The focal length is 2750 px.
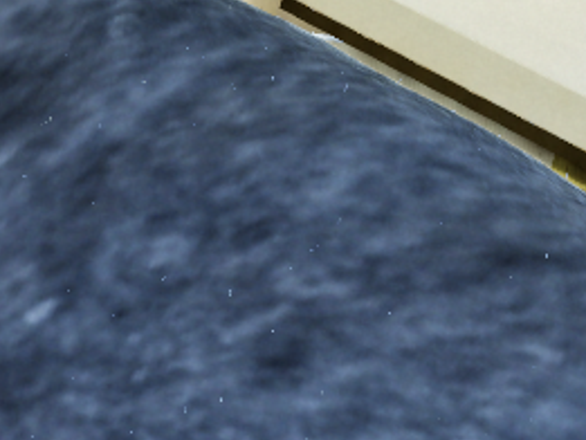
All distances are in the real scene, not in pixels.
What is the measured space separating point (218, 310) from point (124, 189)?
1.7cm

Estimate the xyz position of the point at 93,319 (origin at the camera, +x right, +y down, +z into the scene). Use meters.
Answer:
(-0.021, 0.010, 0.286)

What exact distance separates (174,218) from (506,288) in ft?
0.126

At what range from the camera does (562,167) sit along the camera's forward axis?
1014 millimetres

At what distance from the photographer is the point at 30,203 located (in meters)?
0.293

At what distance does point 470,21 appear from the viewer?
106.5 centimetres

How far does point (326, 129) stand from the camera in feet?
1.025

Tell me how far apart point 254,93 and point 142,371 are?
0.142ft

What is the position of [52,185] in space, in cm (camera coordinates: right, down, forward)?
(-2.6, -0.4, 29.5)

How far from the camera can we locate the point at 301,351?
0.291m

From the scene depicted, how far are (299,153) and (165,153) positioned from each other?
0.016 m

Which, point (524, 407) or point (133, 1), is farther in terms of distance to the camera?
point (133, 1)

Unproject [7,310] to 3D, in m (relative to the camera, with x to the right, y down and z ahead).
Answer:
(-0.030, 0.009, 0.284)

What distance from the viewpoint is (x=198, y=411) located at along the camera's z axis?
0.929 feet

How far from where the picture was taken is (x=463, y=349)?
11.76 inches

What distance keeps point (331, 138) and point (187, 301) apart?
0.032 meters

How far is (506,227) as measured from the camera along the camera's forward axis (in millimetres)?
312

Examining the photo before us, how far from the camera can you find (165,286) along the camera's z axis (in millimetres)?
291
